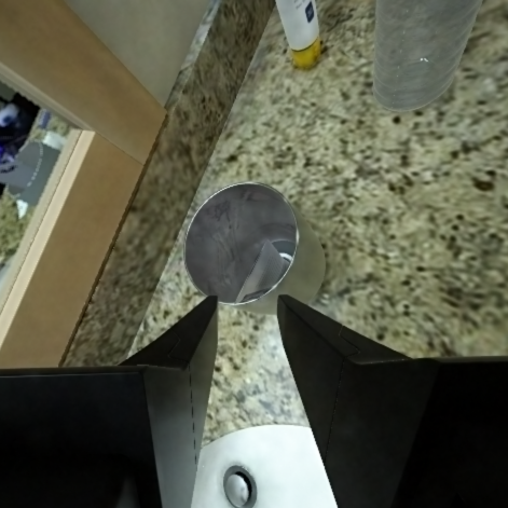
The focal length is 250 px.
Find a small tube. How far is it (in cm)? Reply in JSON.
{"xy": [257, 282], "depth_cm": 13.4}
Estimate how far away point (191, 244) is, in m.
0.177
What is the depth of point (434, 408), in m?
0.037
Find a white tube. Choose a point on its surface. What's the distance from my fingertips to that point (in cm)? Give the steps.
Where the fingertips would meet: at (247, 308), depth ≈ 10.9 cm
White tube: at (303, 15), depth ≈ 24.2 cm
Ahead = object depth - fingertip depth = 24.2 - 10.9 = 13.3 cm
Right of the fingertips ≈ 5.9 cm
Down from the fingertips ≈ -25.6 cm
Total distance = √(ahead² + right² + down²) = √(13.3² + 5.9² + (-25.6)²) = 29.4 cm
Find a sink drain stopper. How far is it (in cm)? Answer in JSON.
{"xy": [239, 486], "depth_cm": 36.3}
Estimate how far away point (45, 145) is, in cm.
19.6
